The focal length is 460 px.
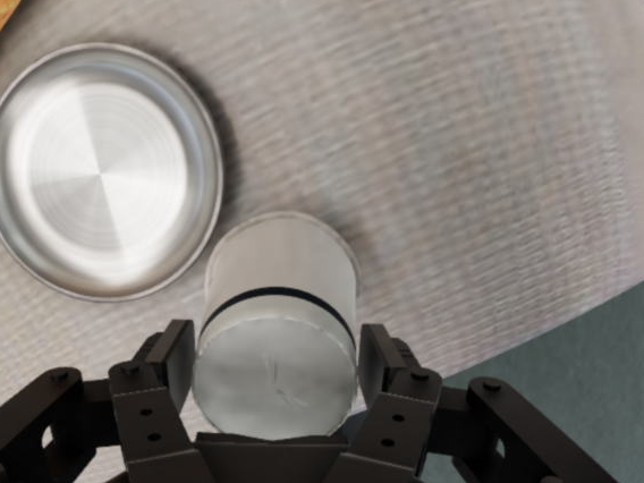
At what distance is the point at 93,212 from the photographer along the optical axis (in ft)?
0.743

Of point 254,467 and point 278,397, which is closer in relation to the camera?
point 254,467

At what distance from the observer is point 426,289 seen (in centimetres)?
26.1

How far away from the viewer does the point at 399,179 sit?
23.7cm

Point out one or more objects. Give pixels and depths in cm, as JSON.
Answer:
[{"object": "metal dish", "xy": [108, 164], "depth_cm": 21.9}, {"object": "white cup", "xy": [269, 288], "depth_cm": 13.7}]

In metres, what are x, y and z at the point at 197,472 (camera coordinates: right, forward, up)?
(-0.018, 0.059, -0.034)

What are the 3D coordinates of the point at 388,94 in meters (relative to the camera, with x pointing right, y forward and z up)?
(0.034, 0.222, 0.075)

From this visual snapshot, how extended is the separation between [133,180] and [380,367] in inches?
6.59

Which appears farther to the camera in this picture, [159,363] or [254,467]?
[159,363]

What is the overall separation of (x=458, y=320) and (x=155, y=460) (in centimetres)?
23.7

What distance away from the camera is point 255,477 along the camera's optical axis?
0.231 feet

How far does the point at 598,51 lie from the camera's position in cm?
21.8

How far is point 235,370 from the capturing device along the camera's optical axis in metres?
0.128

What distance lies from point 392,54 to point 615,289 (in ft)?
0.710

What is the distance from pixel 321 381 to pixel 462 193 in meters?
0.152

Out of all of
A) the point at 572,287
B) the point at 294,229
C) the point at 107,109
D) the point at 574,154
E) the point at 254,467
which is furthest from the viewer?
the point at 572,287

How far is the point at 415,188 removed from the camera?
24.0 cm

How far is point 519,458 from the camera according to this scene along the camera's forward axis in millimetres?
82
